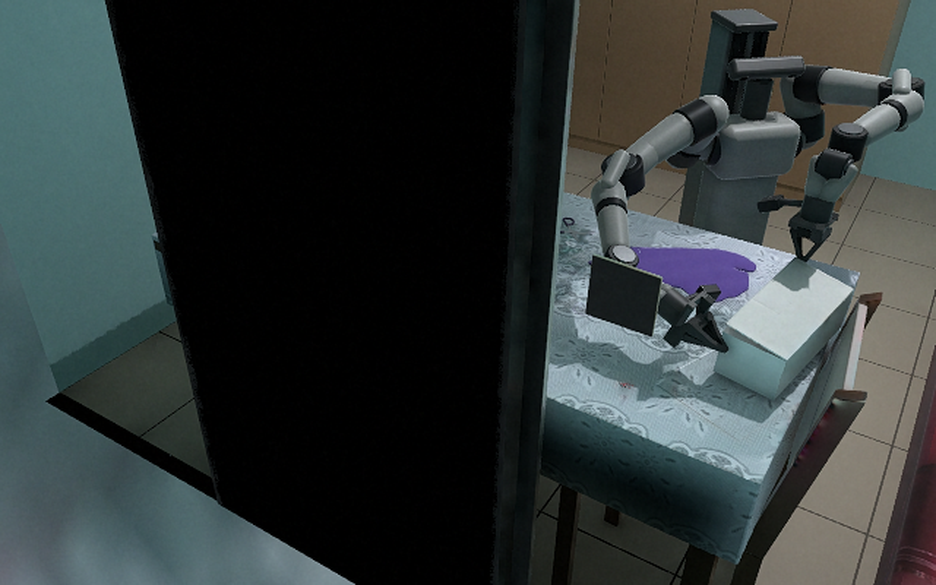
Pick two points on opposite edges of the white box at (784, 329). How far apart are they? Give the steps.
Real size: about 16.7 cm
Endpoints: (750, 298), (813, 356)
Size in the image = sqrt((813 - 750)^2 + (356 - 298)^2) = 86 px
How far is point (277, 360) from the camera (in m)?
1.755
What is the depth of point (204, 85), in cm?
147.0
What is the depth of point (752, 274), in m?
1.836
